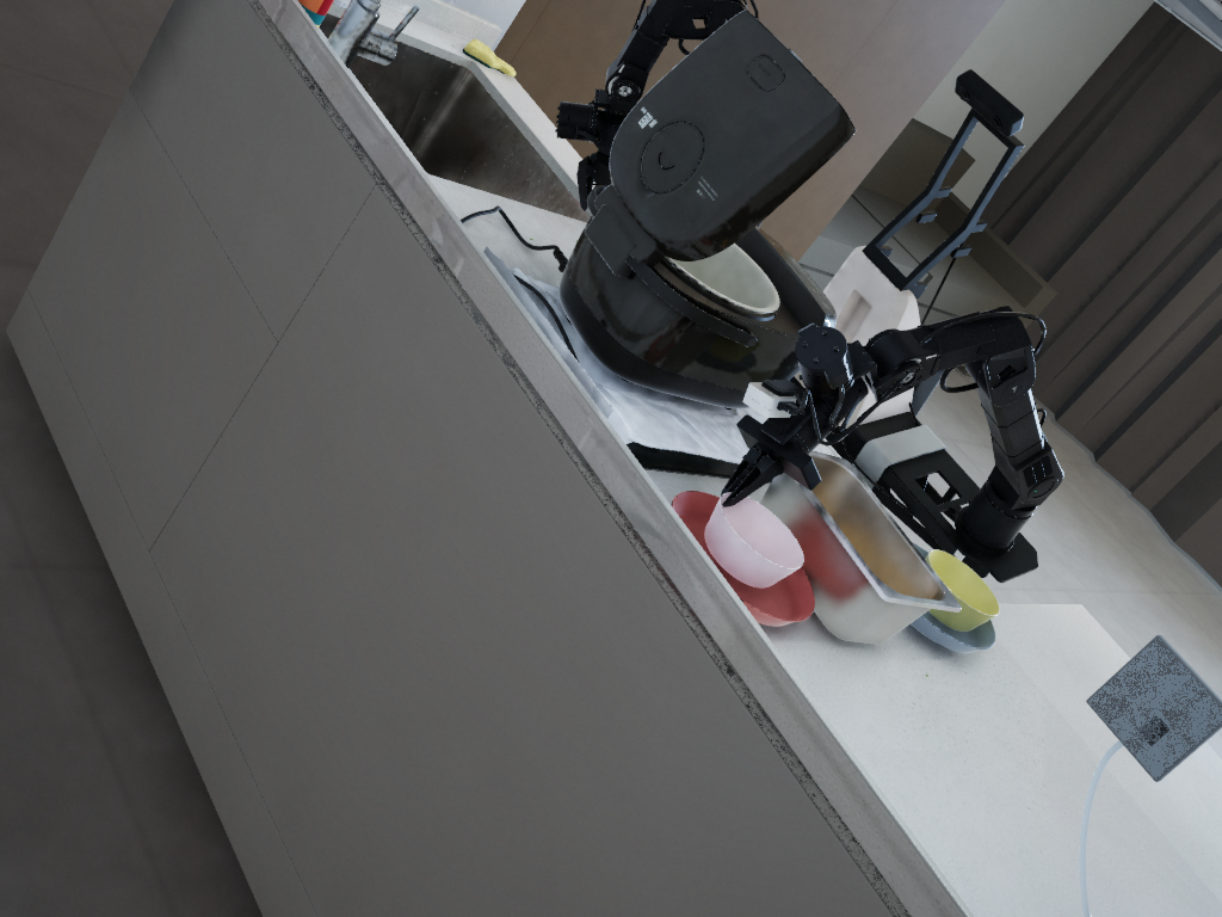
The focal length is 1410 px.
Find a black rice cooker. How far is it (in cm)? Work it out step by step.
Location: (750, 116)
Edges: (668, 393), (782, 42)
Size in the image = sqrt((782 - 668)**2 + (393 - 42)**2) = 369 px
Actual size ~ 44.8 cm
Distance from the camera = focal length * actual size / size in the image = 1410 * 44.8 / 369 = 171.2 cm
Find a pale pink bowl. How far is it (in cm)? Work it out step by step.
Location: (754, 534)
Edges: (715, 507), (785, 577)
Size in the image = sqrt((785 - 715)**2 + (577 - 507)**2) = 99 px
Actual size ~ 10.7 cm
Distance from the camera = focal length * actual size / size in the image = 1410 * 10.7 / 99 = 152.4 cm
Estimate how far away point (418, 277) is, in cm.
181.3
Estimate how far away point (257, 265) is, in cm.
205.1
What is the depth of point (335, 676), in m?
1.858
